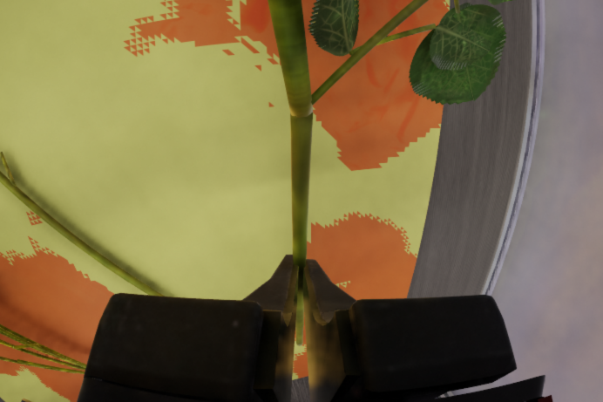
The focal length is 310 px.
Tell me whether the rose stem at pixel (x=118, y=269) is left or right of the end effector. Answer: To center on the rose stem at pixel (x=118, y=269), the arm must translate left.
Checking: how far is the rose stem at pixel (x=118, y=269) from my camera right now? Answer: The depth at the rose stem at pixel (x=118, y=269) is 185 mm.
